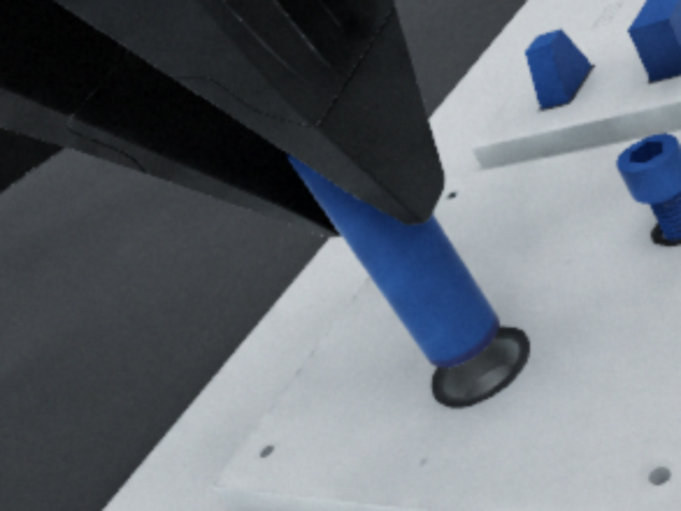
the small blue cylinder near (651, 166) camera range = 16.3 centimeters
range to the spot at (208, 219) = 40.3 centimeters
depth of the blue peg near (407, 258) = 15.7 centimeters
